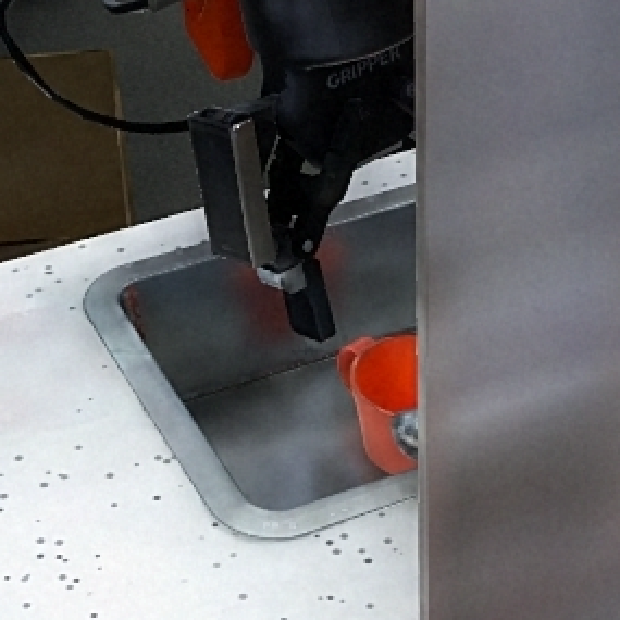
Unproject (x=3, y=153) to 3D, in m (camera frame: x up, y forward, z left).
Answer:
(0.116, 1.517, 0.228)

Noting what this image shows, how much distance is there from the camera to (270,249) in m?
0.79

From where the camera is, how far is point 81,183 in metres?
1.54

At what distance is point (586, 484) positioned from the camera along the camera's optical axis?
52.0 cm

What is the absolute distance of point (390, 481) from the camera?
0.77 meters

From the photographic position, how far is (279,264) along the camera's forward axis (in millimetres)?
799

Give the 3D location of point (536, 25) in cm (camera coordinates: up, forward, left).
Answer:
(5.9, 42.5, -4.7)

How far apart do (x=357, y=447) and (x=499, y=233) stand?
0.44 m

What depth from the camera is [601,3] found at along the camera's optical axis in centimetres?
42.9

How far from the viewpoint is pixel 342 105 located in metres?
0.80

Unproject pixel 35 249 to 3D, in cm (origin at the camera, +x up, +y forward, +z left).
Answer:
(3.8, 129.6, 17.4)

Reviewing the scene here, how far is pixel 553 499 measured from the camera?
1.698ft

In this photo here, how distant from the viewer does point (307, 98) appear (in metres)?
0.79
